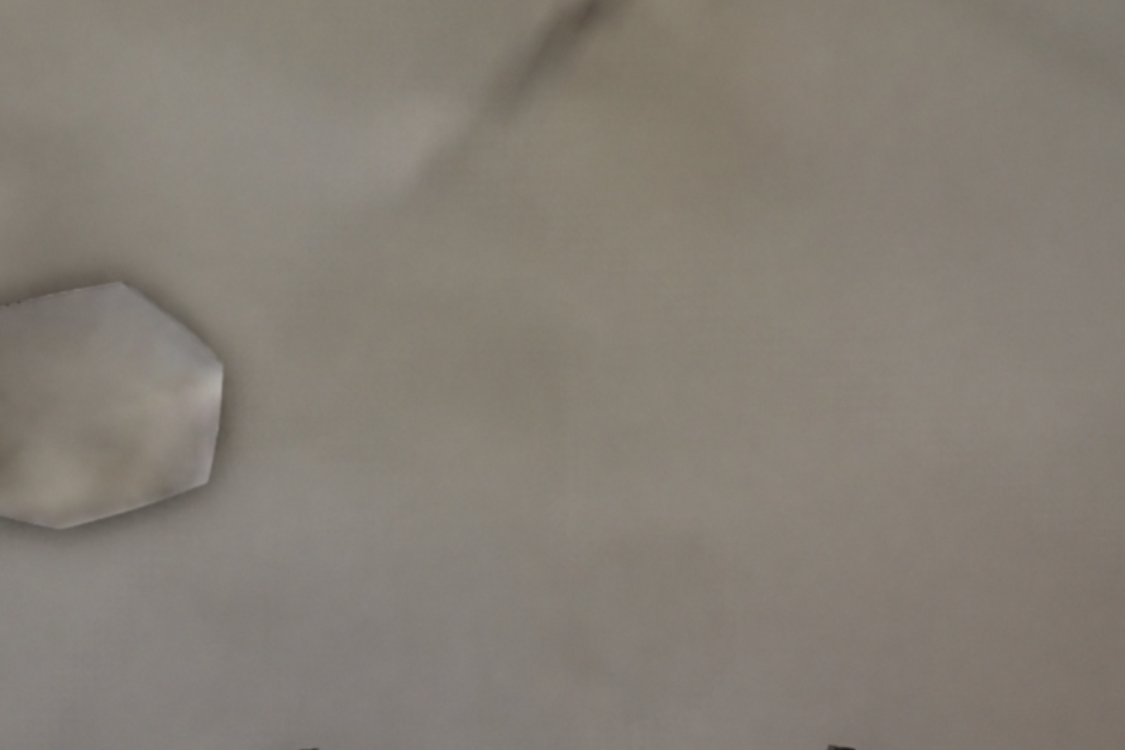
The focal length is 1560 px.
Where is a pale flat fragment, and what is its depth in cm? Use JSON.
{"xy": [117, 394], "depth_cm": 19.3}
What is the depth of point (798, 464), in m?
0.202
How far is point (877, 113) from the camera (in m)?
0.199
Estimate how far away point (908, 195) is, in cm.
20.0
